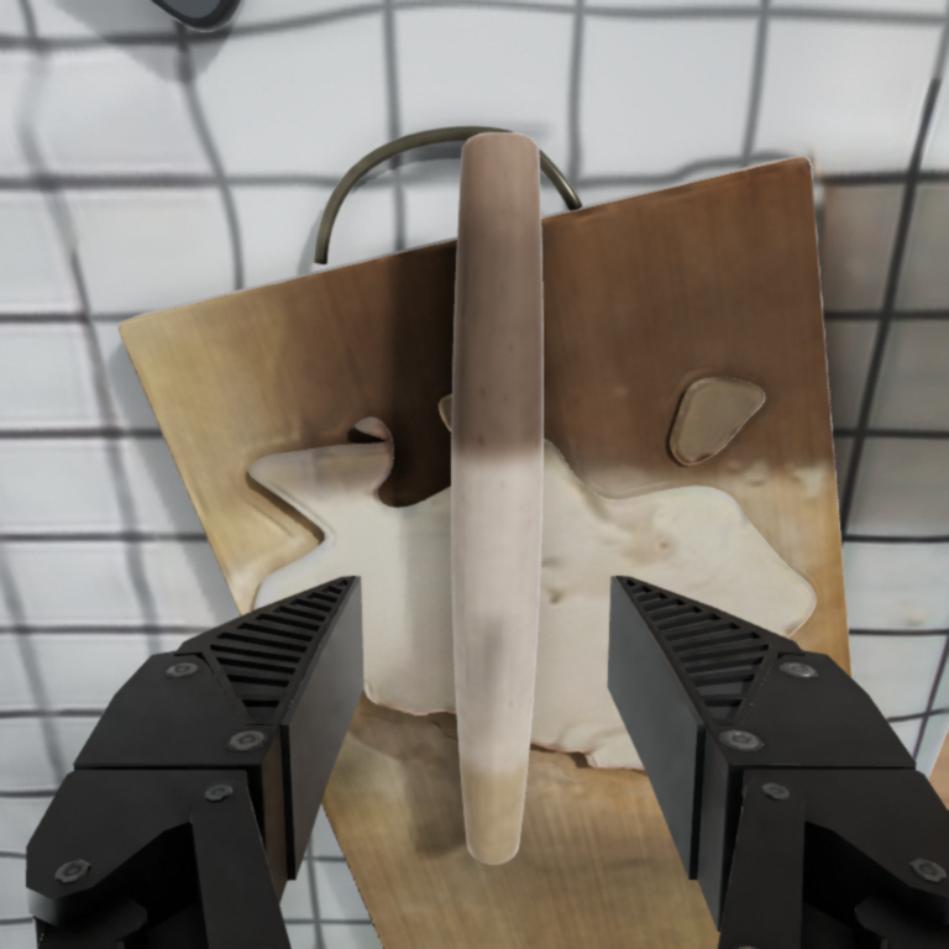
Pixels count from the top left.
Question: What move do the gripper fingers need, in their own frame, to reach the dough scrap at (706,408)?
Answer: 6.5 cm right, then 4.8 cm up, then 4.8 cm forward

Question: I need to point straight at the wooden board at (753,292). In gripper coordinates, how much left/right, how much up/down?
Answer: 7.5 cm right, then 8.0 cm up

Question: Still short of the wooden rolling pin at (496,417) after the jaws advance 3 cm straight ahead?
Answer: no

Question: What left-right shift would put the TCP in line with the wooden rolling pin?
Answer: 0.3 cm right

